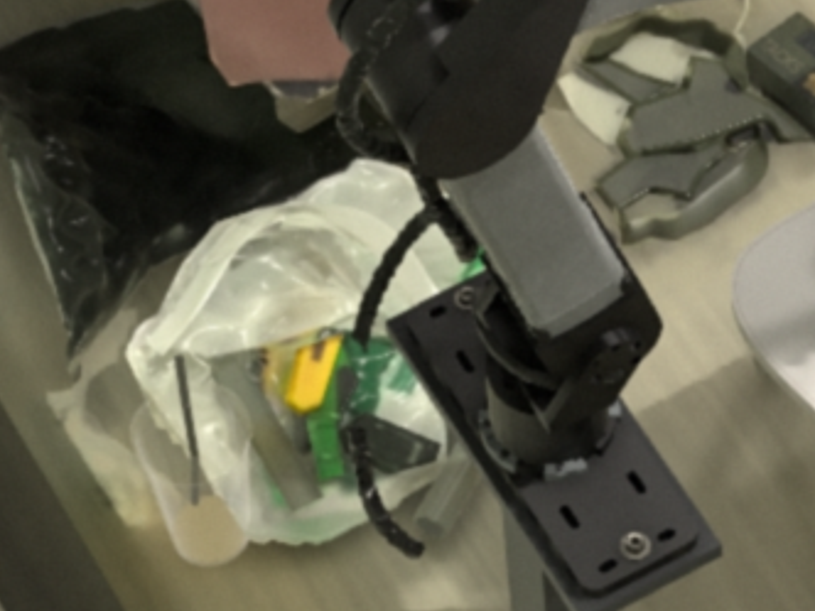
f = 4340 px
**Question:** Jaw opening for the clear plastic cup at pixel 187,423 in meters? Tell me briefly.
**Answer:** Probably around 0.06m.

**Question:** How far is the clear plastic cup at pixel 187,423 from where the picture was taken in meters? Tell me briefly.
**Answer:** Its depth is about 2.40m.

